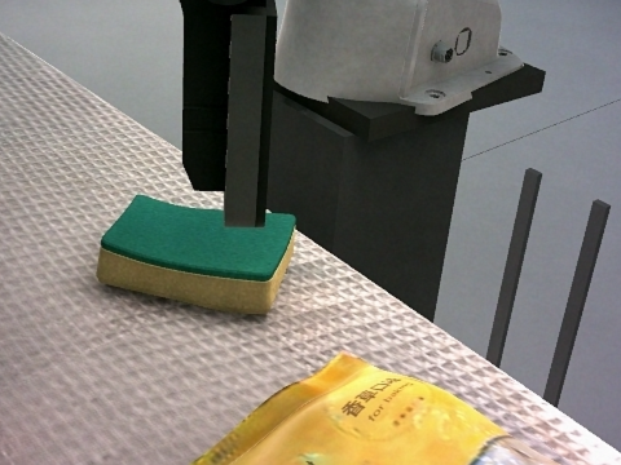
[request] how far away is the spot at (512, 70) from the camera in this shot
Use mm. Reply in plain English.
[reply] Its depth is about 822 mm.
[request] I want to know how far the spot at (192, 110) is from the camera. Use mm. Reply in plain English.
[reply] Depth: 152 mm.
[request] Estimate how far the green sponge at (148, 234) lies from the spot at (192, 110) in the physical scene. Use mm. Reply in plain English.
[reply] My estimate is 381 mm.
[request] Based on this photo, what's the distance between the spot at (478, 451) and the spot at (335, 292) (mm)? Reply in plain English.
[reply] About 180 mm.
[request] Give me the depth of the spot at (132, 446). Use mm. Reply in plain English.
[reply] The camera is 424 mm from the spot at (132, 446).
[request] Find the distance between the green sponge at (148, 234) and the camera. Use mm. Reply in plain English.
[reply] The depth is 526 mm.
[request] delta depth the spot at (369, 243) vs the spot at (478, 451) (mm)? Reply in plain English.
[reply] Roughly 426 mm.
